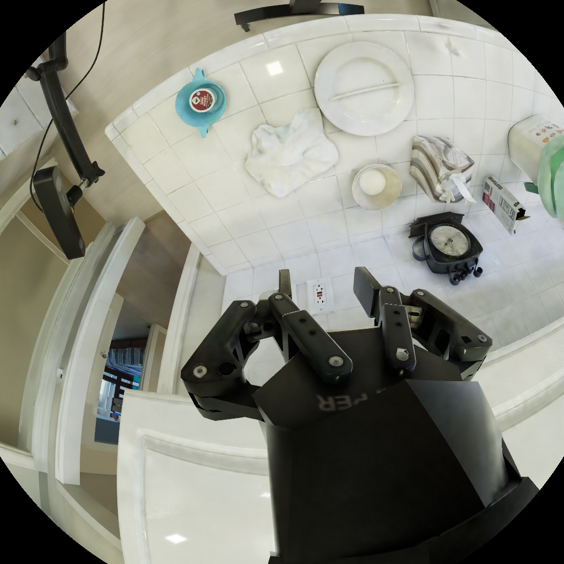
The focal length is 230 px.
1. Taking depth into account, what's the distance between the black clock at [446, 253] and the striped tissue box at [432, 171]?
Looks like 25.1 cm.
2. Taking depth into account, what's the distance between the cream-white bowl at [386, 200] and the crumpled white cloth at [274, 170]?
Looks like 28.7 cm.
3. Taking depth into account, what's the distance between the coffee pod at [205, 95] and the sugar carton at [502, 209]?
Looks like 79.3 cm.
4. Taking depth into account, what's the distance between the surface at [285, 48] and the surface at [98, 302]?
Looks like 161.0 cm.
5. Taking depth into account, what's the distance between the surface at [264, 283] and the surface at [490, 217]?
Looks like 85.4 cm.
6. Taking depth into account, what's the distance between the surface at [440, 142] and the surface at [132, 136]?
Looks like 71.6 cm.
